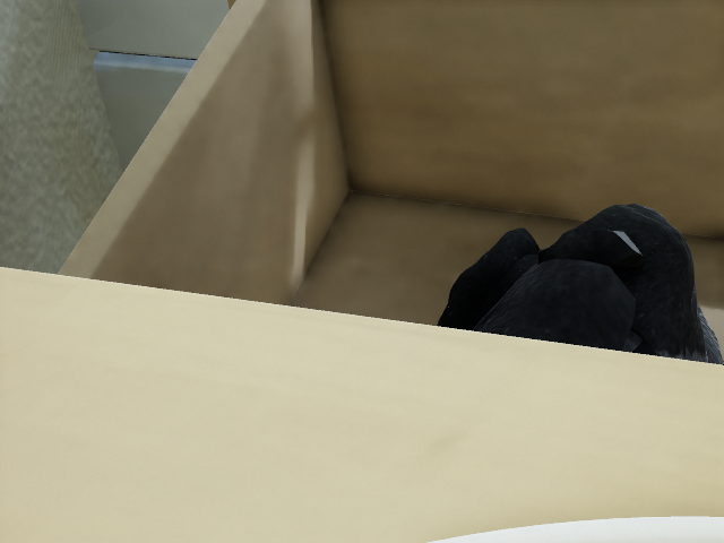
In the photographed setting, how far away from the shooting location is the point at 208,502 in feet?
1.15

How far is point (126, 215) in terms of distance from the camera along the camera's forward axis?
0.54m

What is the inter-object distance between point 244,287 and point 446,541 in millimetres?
310

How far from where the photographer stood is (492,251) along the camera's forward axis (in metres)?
0.57

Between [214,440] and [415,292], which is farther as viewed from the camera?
[415,292]

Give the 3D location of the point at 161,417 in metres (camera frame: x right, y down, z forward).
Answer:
(-0.032, 0.024, 0.366)

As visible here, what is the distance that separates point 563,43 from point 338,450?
0.936ft

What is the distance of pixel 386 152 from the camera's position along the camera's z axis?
668mm

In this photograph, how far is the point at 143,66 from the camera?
793 millimetres

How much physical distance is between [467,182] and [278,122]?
0.231 ft

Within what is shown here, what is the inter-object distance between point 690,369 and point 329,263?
30.7 centimetres

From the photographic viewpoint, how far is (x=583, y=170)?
25.46 inches

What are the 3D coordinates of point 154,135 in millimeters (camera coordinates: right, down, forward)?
(-51, -34, 562)

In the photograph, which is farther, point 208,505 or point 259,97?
point 259,97

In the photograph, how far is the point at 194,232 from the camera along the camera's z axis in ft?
1.89

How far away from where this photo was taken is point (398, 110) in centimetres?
65.5

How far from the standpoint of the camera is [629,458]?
1.133 feet

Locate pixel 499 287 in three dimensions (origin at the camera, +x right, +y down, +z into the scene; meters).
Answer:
(0.035, 0.004, 0.572)

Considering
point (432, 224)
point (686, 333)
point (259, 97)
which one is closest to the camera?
point (686, 333)

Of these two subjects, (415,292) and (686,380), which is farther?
(415,292)

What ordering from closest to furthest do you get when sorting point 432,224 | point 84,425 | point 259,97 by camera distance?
point 84,425
point 259,97
point 432,224

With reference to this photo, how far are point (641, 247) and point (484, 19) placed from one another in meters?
0.09

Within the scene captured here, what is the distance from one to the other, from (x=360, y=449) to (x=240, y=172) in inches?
10.00
